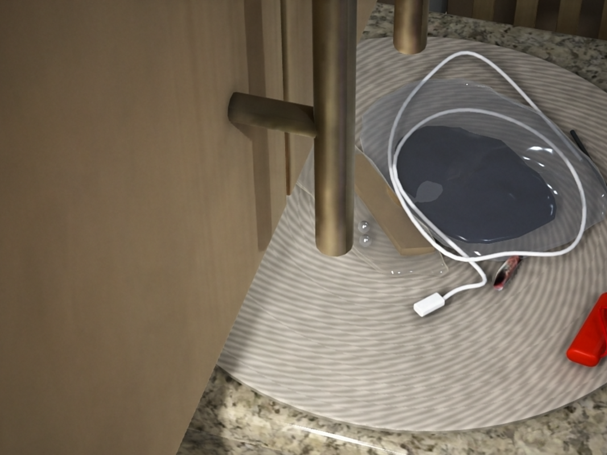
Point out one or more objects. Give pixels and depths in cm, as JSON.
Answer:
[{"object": "clear plastic bag", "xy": [470, 136], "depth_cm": 116.3}, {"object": "white cable", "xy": [431, 306], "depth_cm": 105.5}]

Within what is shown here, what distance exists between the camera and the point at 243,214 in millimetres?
430

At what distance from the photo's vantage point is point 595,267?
3.598 ft

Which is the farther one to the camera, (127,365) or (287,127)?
(287,127)

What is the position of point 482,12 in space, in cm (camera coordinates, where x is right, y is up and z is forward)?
(19.5, 23.5, 152.4)

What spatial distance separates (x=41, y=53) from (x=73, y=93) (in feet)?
0.06

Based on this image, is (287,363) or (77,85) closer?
(77,85)

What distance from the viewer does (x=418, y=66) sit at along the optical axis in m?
1.27

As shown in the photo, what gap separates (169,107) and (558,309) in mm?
765

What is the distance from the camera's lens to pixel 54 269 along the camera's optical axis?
0.29 meters

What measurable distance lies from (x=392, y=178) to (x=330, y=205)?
2.462 ft

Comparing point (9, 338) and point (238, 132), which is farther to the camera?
point (238, 132)

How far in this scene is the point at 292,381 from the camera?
1025 mm

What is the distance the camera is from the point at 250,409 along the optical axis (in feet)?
3.33

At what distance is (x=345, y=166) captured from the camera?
393 millimetres

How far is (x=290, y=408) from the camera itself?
1015 millimetres

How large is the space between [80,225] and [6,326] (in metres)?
0.04

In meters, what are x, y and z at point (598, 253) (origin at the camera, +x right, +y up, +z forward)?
(0.233, -0.020, 1.107)
